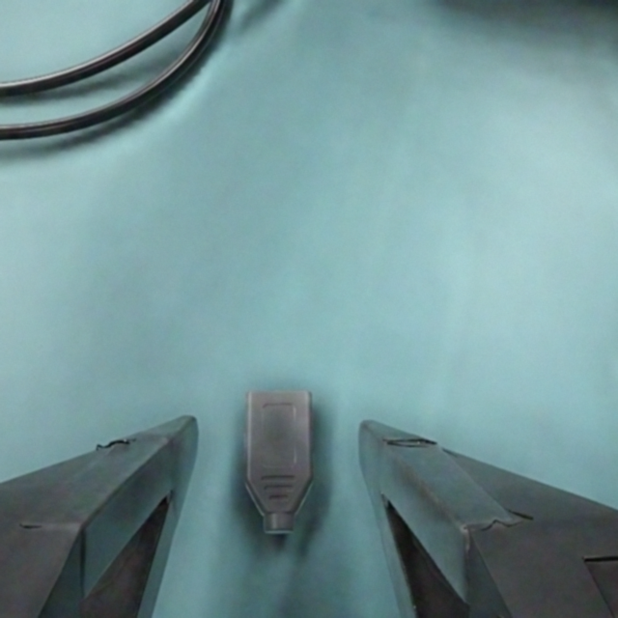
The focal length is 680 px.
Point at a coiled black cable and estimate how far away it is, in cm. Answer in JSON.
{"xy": [157, 35], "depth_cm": 22.5}
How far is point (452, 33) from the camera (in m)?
0.244
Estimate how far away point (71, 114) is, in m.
0.224
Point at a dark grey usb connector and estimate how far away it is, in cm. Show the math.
Pixel: (268, 442)
Endpoints: (279, 390), (279, 532)
Size in pixels = 532 − 390 = 142 px
Real size ≈ 3.5 cm
Depth = focal length × real size / size in pixels = 680 × 3.5 / 142 = 16.8 cm
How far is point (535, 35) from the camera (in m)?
0.245
